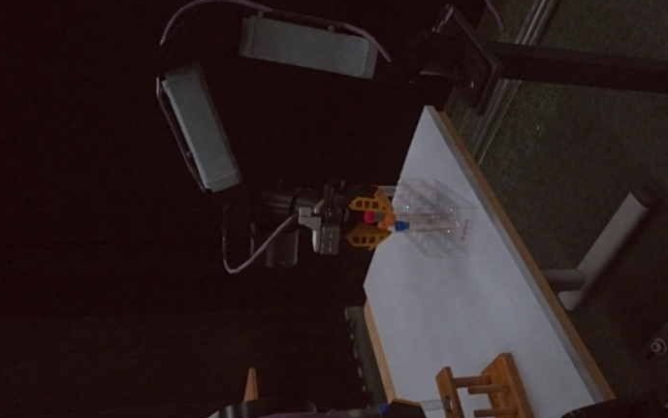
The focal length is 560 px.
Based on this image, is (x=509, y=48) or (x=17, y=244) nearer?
(x=509, y=48)

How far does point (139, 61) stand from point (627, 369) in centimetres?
153.3

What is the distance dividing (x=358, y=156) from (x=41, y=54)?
1.085 metres

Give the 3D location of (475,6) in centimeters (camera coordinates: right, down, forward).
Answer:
(45.2, -64.7, 177.9)

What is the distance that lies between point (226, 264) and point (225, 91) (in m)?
1.011

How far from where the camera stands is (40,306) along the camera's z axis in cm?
197.9

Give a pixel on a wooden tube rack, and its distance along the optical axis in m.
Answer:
(499, 386), 0.707 m

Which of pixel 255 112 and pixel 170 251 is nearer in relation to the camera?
pixel 255 112

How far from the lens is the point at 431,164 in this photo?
976 mm

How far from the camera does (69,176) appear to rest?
6.226 feet

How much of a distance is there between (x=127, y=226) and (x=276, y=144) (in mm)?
646

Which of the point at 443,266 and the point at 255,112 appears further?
the point at 255,112

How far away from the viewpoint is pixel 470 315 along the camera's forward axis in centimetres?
84.0

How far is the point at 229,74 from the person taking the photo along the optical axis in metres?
1.727

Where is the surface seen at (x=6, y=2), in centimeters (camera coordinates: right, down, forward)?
(-83.0, -52.3, 144.0)

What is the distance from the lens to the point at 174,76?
2.444 ft

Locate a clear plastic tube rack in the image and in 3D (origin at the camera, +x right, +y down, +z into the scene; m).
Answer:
(451, 211), at (0.170, 0.004, 0.805)

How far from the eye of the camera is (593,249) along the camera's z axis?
4.469 ft

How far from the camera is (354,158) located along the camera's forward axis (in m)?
2.128
